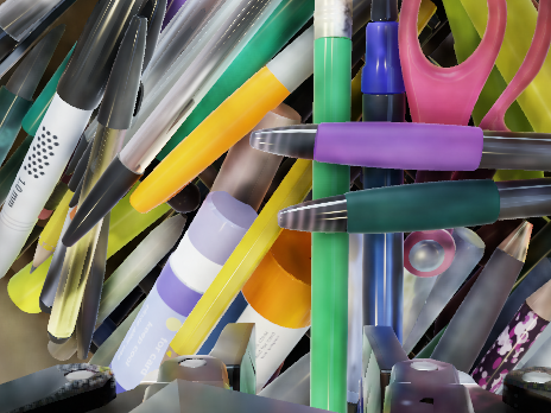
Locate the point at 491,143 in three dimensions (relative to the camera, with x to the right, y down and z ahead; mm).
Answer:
(49, -14, 157)

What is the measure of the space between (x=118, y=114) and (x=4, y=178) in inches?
2.83

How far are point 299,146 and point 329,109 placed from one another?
1.4cm

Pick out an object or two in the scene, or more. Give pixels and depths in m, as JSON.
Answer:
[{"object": "pink scissors", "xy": [425, 99], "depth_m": 0.167}, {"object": "blue pen", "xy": [382, 70], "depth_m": 0.167}]

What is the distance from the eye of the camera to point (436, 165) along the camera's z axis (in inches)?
6.27

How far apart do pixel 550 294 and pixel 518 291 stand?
0.058 ft

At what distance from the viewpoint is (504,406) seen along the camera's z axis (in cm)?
12.0

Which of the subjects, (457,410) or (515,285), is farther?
(515,285)

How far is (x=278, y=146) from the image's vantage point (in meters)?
0.162

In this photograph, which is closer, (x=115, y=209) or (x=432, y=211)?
(x=432, y=211)

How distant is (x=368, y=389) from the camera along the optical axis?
14.5 cm

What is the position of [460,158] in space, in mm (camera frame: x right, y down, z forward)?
(42, -11, 157)

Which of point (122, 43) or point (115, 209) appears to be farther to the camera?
point (115, 209)

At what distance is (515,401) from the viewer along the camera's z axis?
114 mm

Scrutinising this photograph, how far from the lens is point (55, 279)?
9.21 inches

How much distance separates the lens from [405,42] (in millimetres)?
163

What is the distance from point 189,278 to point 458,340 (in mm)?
76

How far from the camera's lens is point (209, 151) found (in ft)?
0.629
